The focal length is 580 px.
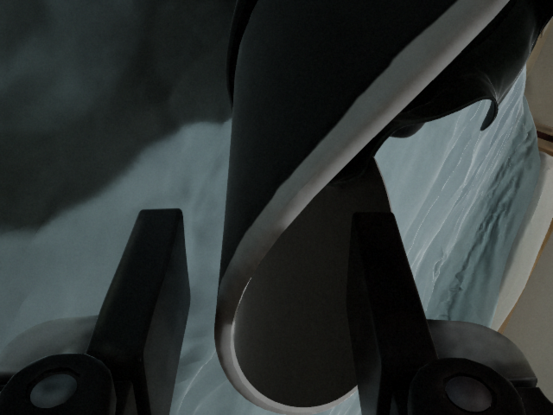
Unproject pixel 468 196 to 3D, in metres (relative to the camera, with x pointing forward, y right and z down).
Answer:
(0.961, 0.319, -0.018)

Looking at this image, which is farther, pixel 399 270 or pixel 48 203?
pixel 48 203

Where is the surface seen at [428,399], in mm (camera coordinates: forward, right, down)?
(60, 16, 20)

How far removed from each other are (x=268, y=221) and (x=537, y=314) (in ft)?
6.457

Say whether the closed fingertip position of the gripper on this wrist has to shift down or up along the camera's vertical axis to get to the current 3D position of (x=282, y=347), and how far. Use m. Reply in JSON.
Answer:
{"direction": "down", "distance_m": 0.024}

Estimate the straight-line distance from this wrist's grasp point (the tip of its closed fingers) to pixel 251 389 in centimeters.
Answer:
2.9

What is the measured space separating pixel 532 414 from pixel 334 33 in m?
0.064

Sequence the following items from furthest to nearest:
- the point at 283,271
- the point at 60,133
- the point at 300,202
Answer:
the point at 60,133
the point at 283,271
the point at 300,202

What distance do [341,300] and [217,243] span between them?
4.70 inches

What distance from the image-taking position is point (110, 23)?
170 mm

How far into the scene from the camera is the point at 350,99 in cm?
8.2

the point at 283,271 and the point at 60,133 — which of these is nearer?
the point at 283,271

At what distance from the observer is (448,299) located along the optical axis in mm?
1207

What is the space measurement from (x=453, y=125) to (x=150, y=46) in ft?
1.364

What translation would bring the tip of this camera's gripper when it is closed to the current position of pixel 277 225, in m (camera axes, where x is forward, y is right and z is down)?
(-0.023, 0.002, -0.006)

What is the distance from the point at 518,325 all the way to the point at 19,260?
191.9 cm

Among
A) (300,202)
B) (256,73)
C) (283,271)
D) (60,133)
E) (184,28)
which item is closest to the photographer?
(300,202)

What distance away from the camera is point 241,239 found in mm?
90

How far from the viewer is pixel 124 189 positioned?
21.3cm

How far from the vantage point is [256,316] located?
126 millimetres

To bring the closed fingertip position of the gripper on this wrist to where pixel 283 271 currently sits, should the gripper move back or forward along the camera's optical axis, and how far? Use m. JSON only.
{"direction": "forward", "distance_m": 0.043}

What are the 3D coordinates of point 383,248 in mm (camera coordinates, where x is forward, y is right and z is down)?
(90, 17, 6)

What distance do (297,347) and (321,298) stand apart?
23 millimetres

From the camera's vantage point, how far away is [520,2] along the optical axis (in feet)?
0.969

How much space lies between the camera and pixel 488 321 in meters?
1.295

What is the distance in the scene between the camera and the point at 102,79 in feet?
0.583

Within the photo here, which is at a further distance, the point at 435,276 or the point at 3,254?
the point at 435,276
